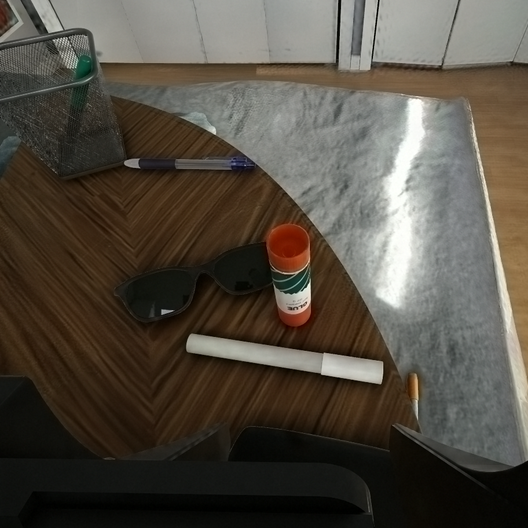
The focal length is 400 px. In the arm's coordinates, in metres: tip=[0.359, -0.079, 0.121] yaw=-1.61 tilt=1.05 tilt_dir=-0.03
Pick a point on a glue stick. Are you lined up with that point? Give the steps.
Glue stick: pixel (296, 299)
Going straight down, the gripper lands at: (311, 465)
Gap right in the picture ≈ -0.010 m
Gap up in the picture ≈ 0.099 m
Picture right, in the arm's axes = (cos(yaw), sin(yaw)) = (cos(-1.61), sin(-1.61)) = (-0.039, -0.999)
Picture up, in the arm's axes = (-sin(yaw), cos(yaw)) = (0.999, -0.039)
Move = gap right × picture right + gap up × picture up = -0.010 × (-0.039, -0.999) + 0.099 × (0.999, -0.039) = (0.099, 0.006) m
New position = tip + move = (0.359, -0.079) + (0.099, 0.006) = (0.458, -0.073) m
Distance to move = √(0.099² + 0.006²) = 0.099 m
Lined up (within 0.02 m)? 0.099 ≥ 0.02, so no
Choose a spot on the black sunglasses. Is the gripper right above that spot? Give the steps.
Black sunglasses: pixel (144, 295)
Going straight down, the gripper lands at: (311, 465)
Gap right in the picture ≈ -0.133 m
Gap up in the picture ≈ 0.117 m
Picture right, in the arm's axes = (cos(yaw), sin(yaw)) = (cos(-1.61), sin(-1.61)) = (-0.039, -0.999)
Picture up, in the arm's axes = (-sin(yaw), cos(yaw)) = (0.999, -0.039)
Move = gap right × picture right + gap up × picture up = -0.133 × (-0.039, -0.999) + 0.117 × (0.999, -0.039) = (0.122, 0.128) m
New position = tip + move = (0.359, -0.079) + (0.122, 0.128) = (0.481, 0.049) m
Distance to move = √(0.122² + 0.128²) = 0.177 m
Lined up (within 0.02 m)? 0.177 ≥ 0.02, so no
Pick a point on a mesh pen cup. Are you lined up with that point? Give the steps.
Mesh pen cup: pixel (89, 167)
Going straight down, the gripper lands at: (311, 465)
Gap right in the picture ≈ -0.231 m
Gap up in the picture ≈ 0.269 m
Picture right, in the arm's axes = (cos(yaw), sin(yaw)) = (cos(-1.61), sin(-1.61)) = (-0.039, -0.999)
Picture up, in the arm's axes = (-sin(yaw), cos(yaw)) = (0.999, -0.039)
Move = gap right × picture right + gap up × picture up = -0.231 × (-0.039, -0.999) + 0.269 × (0.999, -0.039) = (0.278, 0.220) m
New position = tip + move = (0.359, -0.079) + (0.278, 0.220) = (0.637, 0.141) m
Distance to move = √(0.278² + 0.220²) = 0.355 m
Lined up (within 0.02 m)? 0.355 ≥ 0.02, so no
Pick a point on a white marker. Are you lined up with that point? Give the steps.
White marker: pixel (288, 355)
Going straight down, the gripper lands at: (311, 465)
Gap right in the picture ≈ -0.017 m
Gap up in the picture ≈ 0.071 m
Picture right, in the arm's axes = (cos(yaw), sin(yaw)) = (cos(-1.61), sin(-1.61)) = (-0.039, -0.999)
Picture up, in the arm's axes = (-sin(yaw), cos(yaw)) = (0.999, -0.039)
Move = gap right × picture right + gap up × picture up = -0.017 × (-0.039, -0.999) + 0.071 × (0.999, -0.039) = (0.072, 0.014) m
New position = tip + move = (0.359, -0.079) + (0.072, 0.014) = (0.431, -0.065) m
Distance to move = √(0.072² + 0.014²) = 0.073 m
Lined up (within 0.02 m)? 0.073 ≥ 0.02, so no
